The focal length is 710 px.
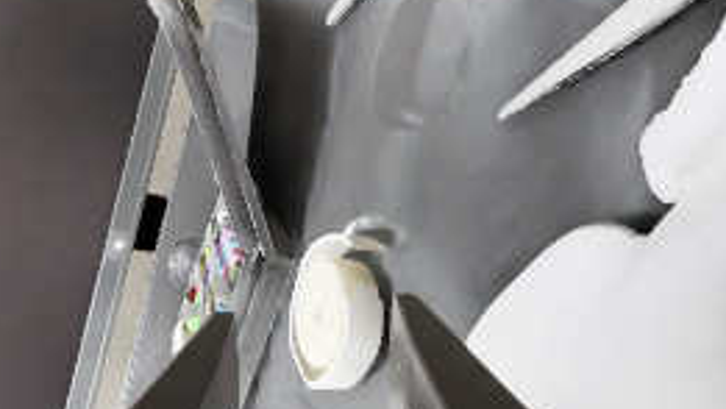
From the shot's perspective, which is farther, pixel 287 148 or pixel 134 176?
pixel 134 176

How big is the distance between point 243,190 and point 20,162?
0.208 m

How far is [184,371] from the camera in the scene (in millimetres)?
74

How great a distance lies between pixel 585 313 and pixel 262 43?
30.9 centimetres

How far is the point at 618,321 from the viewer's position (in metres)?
0.178

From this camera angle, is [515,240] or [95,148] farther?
[95,148]

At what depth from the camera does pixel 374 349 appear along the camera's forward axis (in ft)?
0.938

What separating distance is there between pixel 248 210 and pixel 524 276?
0.539 feet

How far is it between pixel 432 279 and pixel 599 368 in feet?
0.351

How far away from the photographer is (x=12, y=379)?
1.568ft

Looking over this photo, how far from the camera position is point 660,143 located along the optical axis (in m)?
0.189

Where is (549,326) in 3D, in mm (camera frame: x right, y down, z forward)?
(49, 33, 198)

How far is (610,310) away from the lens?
0.183 metres

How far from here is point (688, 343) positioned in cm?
15.8

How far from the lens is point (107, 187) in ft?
1.583

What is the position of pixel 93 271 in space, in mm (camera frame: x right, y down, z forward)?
(-190, 46, 488)

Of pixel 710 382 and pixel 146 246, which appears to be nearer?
pixel 710 382
